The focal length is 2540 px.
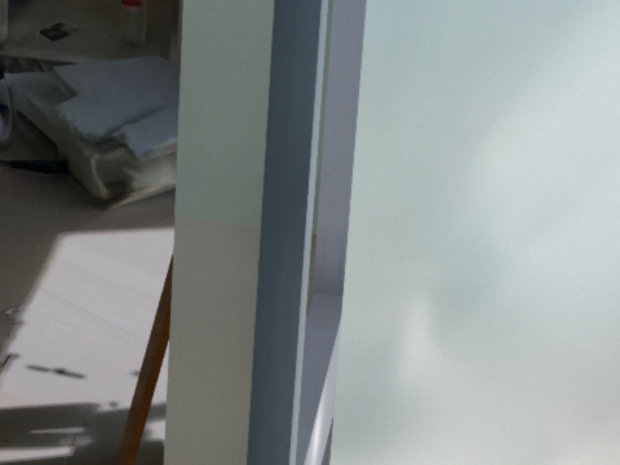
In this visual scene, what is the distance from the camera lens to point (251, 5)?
3.846 meters

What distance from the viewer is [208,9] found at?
151.95 inches

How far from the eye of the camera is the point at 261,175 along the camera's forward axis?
13.078 ft

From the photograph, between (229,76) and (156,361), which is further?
(156,361)

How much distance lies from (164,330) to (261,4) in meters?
0.700

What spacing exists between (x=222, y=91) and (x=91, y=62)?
203.0cm

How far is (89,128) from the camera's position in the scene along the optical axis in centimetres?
564.2

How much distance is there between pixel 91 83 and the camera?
5818mm

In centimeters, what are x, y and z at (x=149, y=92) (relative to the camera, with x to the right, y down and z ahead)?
(-36.8, -32.1, 581.0)

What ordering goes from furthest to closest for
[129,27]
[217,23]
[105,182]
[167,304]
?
[129,27] → [105,182] → [167,304] → [217,23]

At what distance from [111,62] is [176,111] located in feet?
0.915

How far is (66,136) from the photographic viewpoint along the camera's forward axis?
565.7 centimetres

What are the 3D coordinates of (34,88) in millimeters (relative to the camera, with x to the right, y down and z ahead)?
(-636, -332, 5850)

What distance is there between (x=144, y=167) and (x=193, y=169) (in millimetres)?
1651

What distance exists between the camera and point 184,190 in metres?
4.019

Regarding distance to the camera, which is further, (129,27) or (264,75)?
(129,27)

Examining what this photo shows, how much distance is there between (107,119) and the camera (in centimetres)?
568.1

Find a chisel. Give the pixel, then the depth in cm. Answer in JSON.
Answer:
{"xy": [52, 168], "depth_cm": 568.9}
